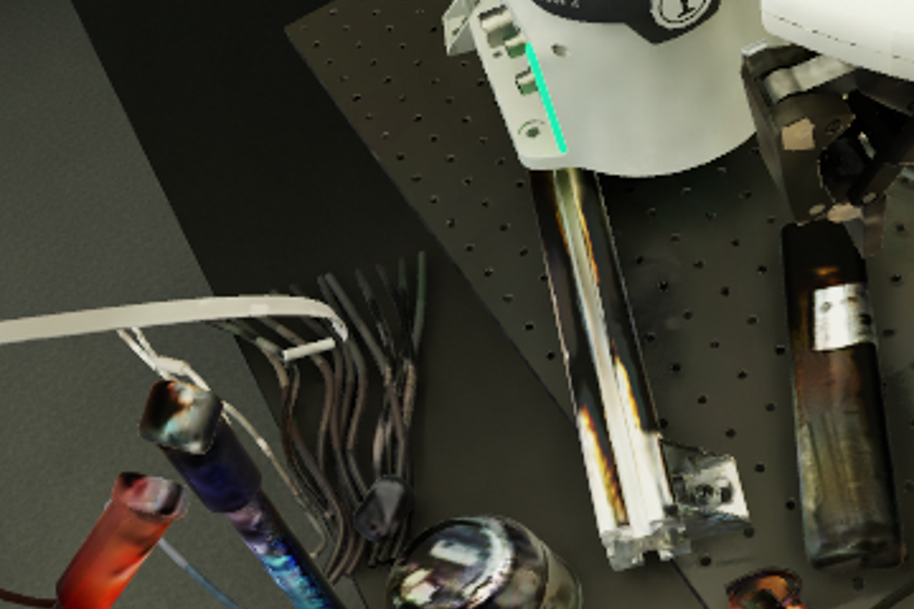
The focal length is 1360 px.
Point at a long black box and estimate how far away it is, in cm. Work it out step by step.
Position in the image: (823, 399)
Endpoints: (792, 399), (883, 390)
Size in pixels = sqrt((883 - 792)^2 + (399 - 390)^2) = 91 px
Physical size: about 4.4 cm
Distance = focal length * physical size / size in pixels = 1360 * 4.4 / 91 = 65.8 cm
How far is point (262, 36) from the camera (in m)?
1.06
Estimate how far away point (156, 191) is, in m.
2.26
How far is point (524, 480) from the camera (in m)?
0.73
